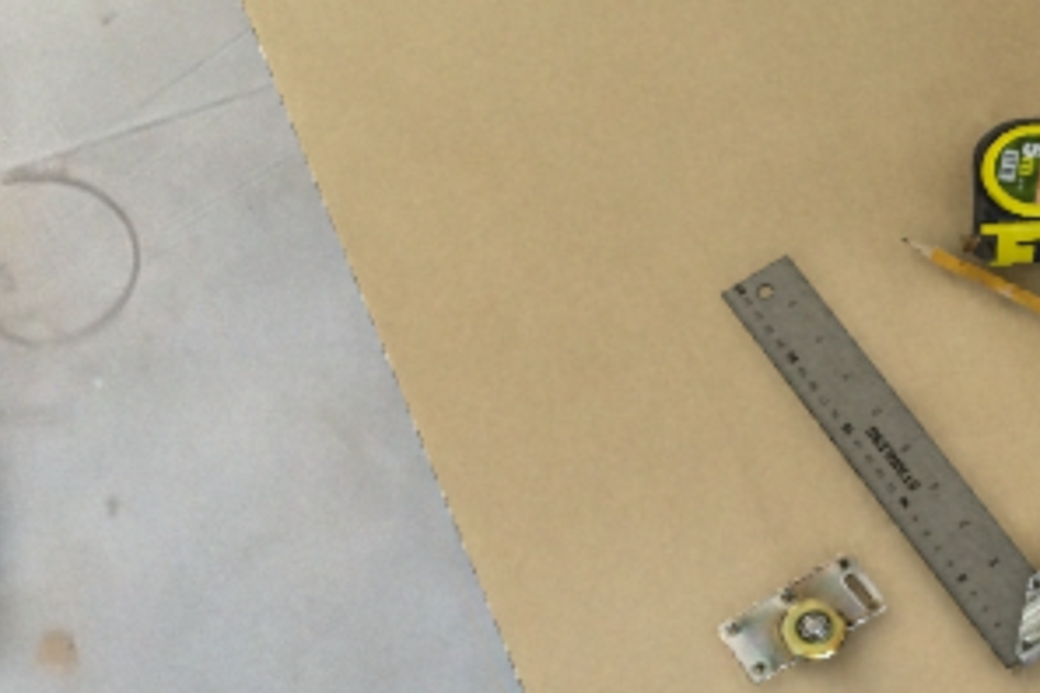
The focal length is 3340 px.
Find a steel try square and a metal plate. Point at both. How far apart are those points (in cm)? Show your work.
Steel try square: pixel (964, 561), depth ≈ 163.1 cm
Metal plate: pixel (821, 614), depth ≈ 161.4 cm
Difference in the image plane ≈ 7.4 cm
Depth difference = 163.1 − 161.4 = 1.7 cm
Distance = √(difference in the image plane² + depth difference²) = √(7.4² + 1.7²) = 7.6 cm
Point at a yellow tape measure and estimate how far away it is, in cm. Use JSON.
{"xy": [1024, 166], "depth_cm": 169.1}
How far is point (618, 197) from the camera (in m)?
1.736
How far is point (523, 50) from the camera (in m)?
1.780
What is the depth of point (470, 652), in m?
2.494
